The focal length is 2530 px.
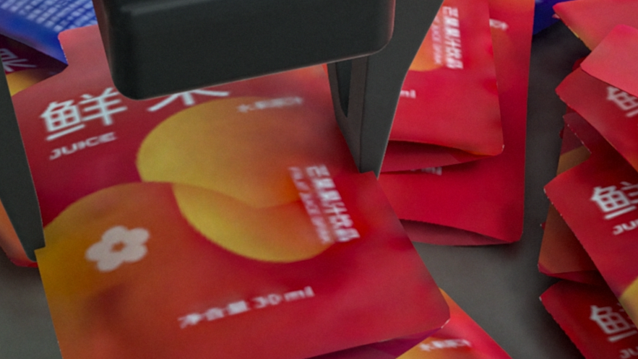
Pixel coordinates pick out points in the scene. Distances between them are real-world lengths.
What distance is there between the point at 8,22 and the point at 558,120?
0.488ft

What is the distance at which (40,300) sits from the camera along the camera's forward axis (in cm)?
59.8

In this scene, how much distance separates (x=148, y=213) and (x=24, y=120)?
0.048 meters

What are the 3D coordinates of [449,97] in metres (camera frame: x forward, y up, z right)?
(0.635, 0.021, 0.033)

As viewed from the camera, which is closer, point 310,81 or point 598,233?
point 310,81

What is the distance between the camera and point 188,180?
0.488 m

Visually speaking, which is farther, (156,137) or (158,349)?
(156,137)

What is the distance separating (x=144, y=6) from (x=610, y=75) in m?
0.265

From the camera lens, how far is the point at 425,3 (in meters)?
0.455

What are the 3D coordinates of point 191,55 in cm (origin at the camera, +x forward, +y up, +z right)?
(35.8, 1.8, -1.8)

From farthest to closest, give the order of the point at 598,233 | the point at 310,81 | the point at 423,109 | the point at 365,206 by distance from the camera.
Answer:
the point at 423,109 → the point at 598,233 → the point at 310,81 → the point at 365,206

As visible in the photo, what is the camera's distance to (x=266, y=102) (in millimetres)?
510

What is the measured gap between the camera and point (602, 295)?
59.7cm

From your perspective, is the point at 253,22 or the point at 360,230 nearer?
the point at 253,22

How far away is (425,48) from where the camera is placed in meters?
0.647

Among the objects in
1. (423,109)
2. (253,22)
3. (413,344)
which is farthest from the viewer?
(423,109)

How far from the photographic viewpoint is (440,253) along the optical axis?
0.622 metres

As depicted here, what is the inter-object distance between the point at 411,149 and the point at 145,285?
0.569 ft

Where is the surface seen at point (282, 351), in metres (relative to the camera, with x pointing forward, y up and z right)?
(0.447, -0.030, -0.006)

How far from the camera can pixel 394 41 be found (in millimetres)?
461

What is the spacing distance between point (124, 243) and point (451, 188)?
168 millimetres

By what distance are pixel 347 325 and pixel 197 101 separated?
0.259 ft

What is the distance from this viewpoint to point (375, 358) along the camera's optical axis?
452 millimetres
